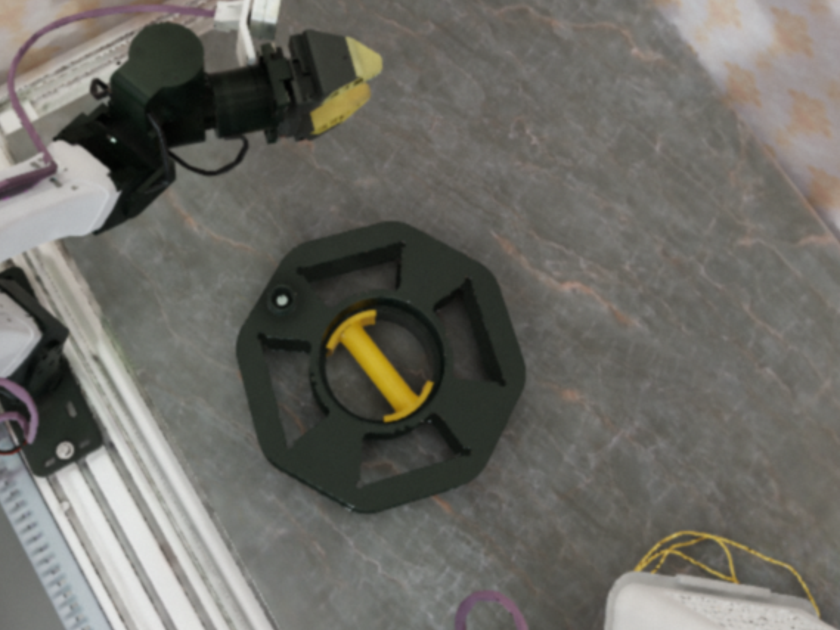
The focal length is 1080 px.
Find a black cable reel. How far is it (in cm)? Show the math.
Position in the image: (455, 407)
Edges: (339, 233), (421, 498)
Apparent size = sqrt((421 - 339)^2 + (498 - 233)^2) = 277 px
Actual size ≈ 25.8 cm
Depth = focal length * actual size / apparent size = 1080 * 25.8 / 277 = 100.6 cm
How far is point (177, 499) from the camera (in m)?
1.039
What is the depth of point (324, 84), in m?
0.885
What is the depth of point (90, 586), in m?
0.998
